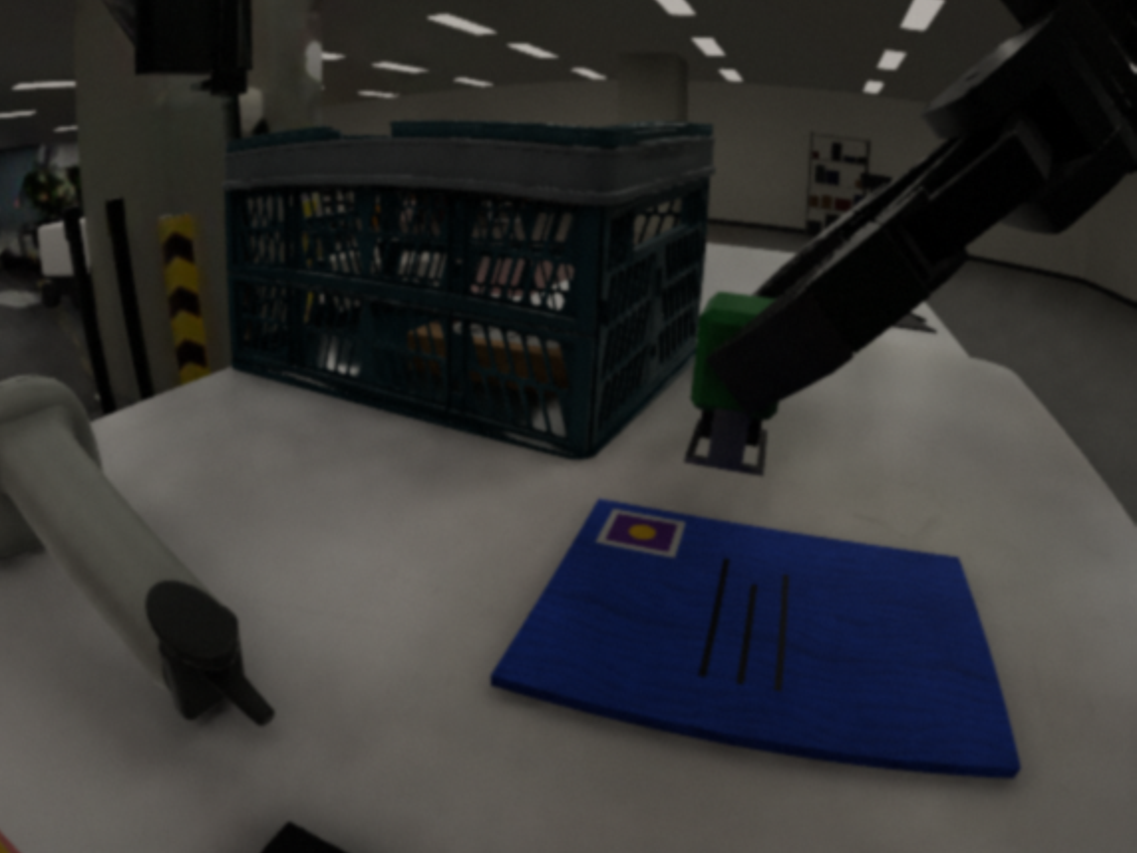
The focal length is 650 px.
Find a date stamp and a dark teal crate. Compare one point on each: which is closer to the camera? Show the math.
Date stamp: at (716, 329), depth ≈ 22.4 cm
Dark teal crate: at (635, 358), depth ≈ 38.3 cm
Depths: 22.4 < 38.3
Closer to the camera: date stamp
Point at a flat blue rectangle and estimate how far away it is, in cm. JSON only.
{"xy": [774, 615], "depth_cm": 20.1}
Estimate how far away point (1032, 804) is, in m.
0.112
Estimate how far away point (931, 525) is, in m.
0.255
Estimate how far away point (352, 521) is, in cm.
27.1
